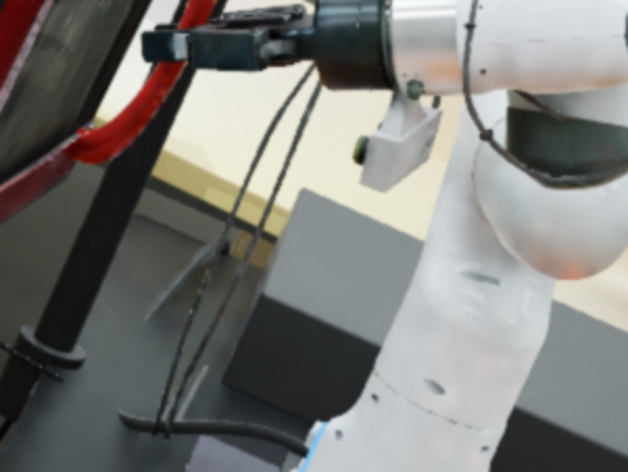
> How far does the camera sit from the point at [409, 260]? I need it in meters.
Around 5.19 m.
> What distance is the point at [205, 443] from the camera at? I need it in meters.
It's 4.74 m away.
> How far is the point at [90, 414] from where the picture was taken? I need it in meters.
Looks like 4.73 m.
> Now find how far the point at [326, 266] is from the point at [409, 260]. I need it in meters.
Approximately 0.14 m.
